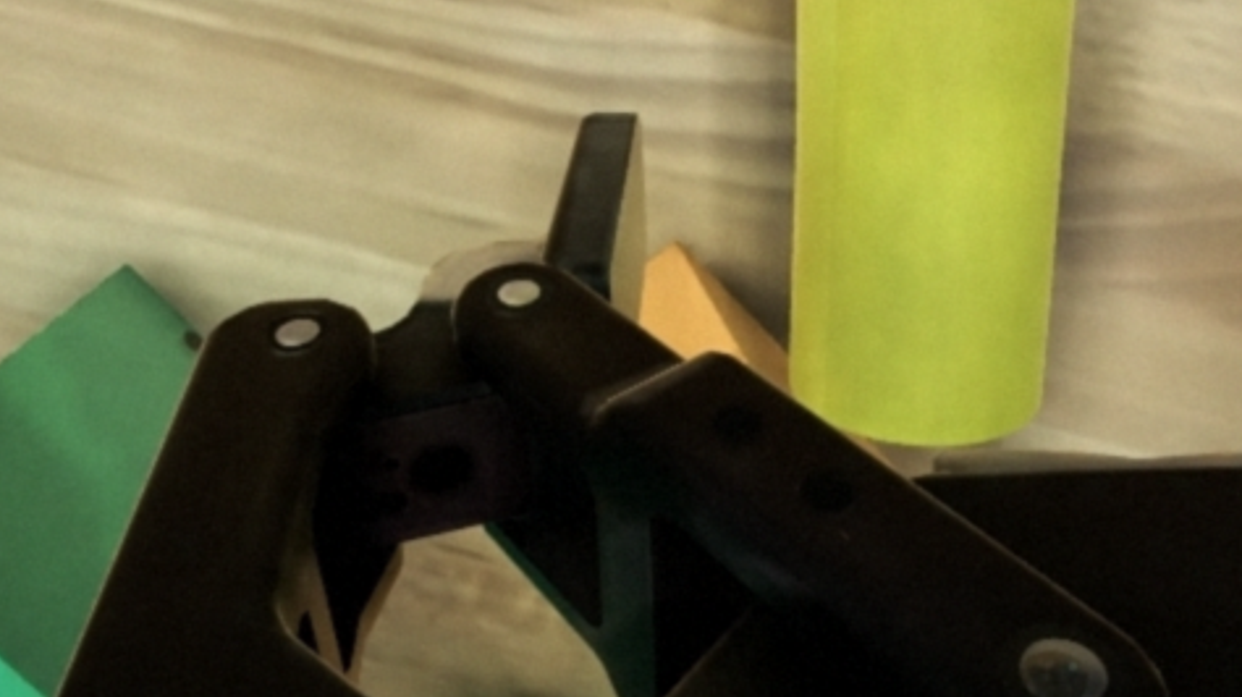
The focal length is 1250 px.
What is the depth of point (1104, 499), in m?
0.091
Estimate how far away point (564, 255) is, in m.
0.121
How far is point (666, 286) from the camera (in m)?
0.204
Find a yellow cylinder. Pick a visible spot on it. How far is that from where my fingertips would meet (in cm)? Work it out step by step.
Where the fingertips would meet: at (973, 134), depth ≈ 16.5 cm
Yellow cylinder: at (913, 210), depth ≈ 16.5 cm
Forward = object depth − fingertip depth = 16.5 − 16.5 = 0.0 cm
Right of the fingertips ≈ -0.8 cm
Down from the fingertips ≈ 1.0 cm
Total distance = √(forward² + right² + down²) = √(0.0² + (-0.8)² + 1.0²) = 1.3 cm
